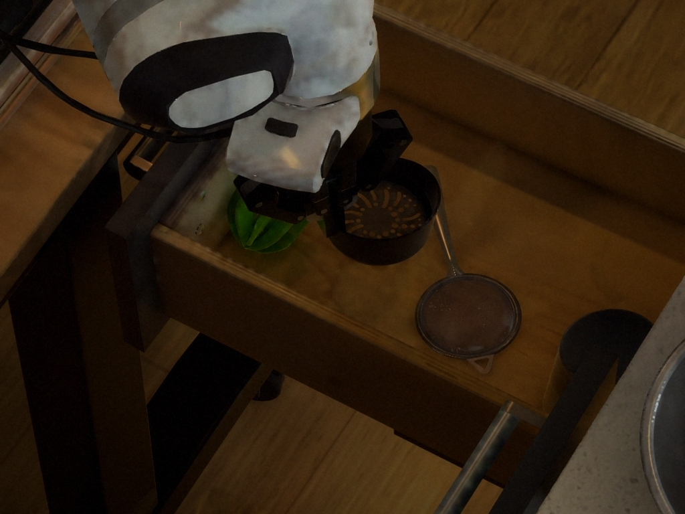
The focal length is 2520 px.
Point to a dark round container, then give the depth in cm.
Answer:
[401,246], 181.6 cm

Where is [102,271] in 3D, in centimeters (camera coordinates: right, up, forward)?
(-18.0, -1.1, 189.8)

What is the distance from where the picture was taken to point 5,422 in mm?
2521

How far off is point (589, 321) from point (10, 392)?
0.925 m

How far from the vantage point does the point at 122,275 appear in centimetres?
182.1

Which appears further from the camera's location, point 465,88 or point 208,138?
point 465,88

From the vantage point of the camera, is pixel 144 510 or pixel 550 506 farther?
pixel 144 510

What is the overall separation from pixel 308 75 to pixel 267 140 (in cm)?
5.5

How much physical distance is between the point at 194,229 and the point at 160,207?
5.1 cm

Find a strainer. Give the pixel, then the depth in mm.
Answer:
[462, 332], 1840 mm

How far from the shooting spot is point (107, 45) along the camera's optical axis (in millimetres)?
1552

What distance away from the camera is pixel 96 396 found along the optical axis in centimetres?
200.8

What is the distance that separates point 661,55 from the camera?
2762 mm

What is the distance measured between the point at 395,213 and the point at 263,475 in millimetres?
628

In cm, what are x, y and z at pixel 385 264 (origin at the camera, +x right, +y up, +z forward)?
(3.1, -0.5, 183.2)

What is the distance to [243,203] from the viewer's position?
1864mm

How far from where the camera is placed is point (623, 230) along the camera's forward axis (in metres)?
1.903

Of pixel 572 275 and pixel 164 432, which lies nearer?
pixel 572 275

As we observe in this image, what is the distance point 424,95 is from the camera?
1959 millimetres
